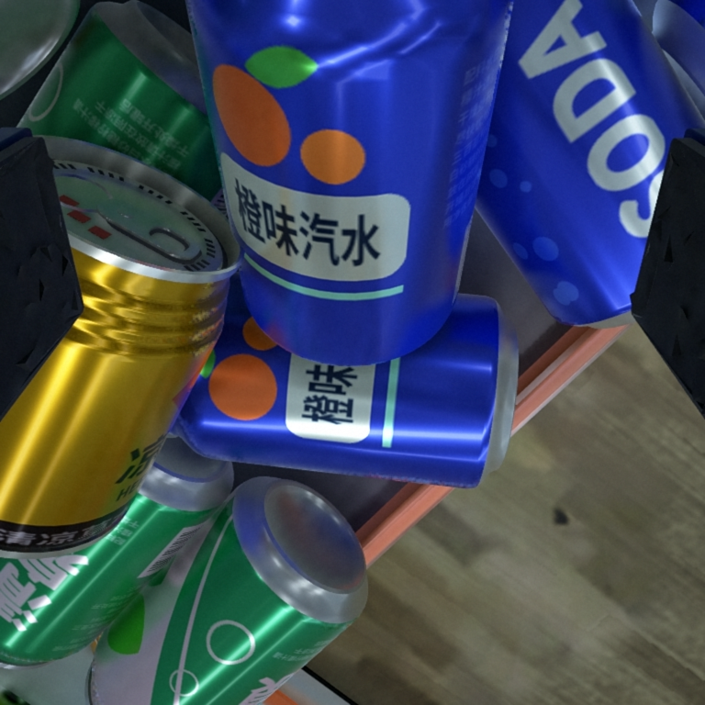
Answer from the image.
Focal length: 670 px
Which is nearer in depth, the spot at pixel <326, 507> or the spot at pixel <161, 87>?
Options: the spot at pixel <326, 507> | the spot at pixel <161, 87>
the spot at pixel <161, 87>
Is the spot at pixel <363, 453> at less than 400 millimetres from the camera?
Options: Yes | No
Yes
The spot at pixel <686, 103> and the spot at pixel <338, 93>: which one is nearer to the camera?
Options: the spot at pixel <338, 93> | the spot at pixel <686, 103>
the spot at pixel <338, 93>
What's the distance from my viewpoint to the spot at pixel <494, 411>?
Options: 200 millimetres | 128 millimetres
200 millimetres
